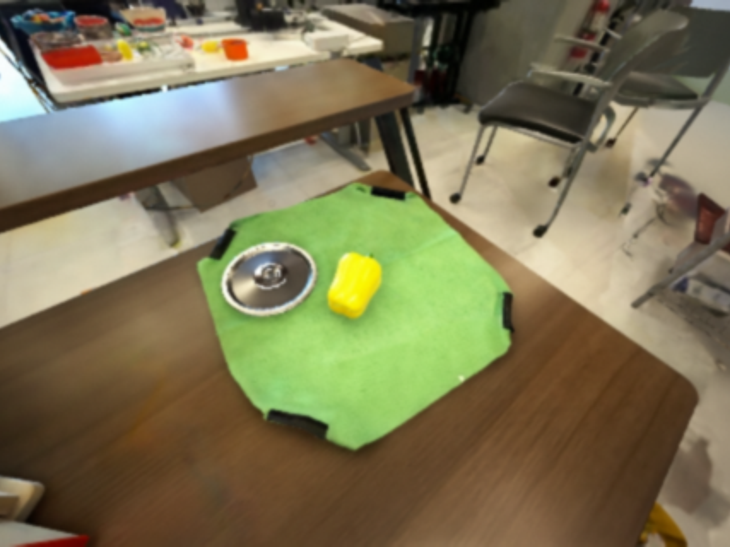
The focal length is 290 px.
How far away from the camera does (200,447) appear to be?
8.69 inches

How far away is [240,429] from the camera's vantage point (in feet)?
0.749

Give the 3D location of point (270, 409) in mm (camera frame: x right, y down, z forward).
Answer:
(-72, 106, 226)

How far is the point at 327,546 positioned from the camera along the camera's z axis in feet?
0.614

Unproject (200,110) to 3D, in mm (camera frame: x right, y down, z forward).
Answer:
(-160, -160, 289)

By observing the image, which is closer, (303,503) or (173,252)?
(303,503)

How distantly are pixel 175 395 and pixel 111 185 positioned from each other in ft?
0.557

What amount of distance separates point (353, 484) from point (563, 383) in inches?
7.94

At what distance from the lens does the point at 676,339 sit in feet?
3.505

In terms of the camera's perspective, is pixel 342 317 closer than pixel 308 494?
No

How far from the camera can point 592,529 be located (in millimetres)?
193

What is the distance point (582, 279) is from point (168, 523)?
152.9cm

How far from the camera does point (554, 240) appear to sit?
1.401 m

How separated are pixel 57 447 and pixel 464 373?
1.050 feet

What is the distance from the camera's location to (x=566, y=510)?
0.199 meters

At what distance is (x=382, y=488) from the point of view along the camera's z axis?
206 millimetres

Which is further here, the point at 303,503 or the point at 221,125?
the point at 221,125
